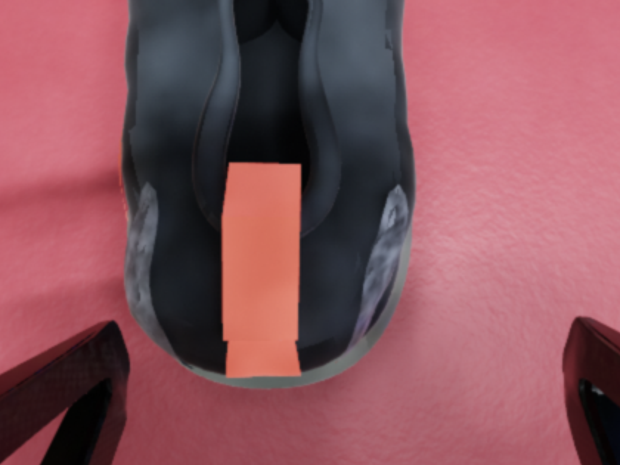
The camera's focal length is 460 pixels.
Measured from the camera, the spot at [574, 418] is 90 millimetres away.
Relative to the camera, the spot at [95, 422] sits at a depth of 95 millimetres.
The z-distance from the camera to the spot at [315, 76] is 111 millimetres.
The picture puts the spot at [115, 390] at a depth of 98 millimetres.
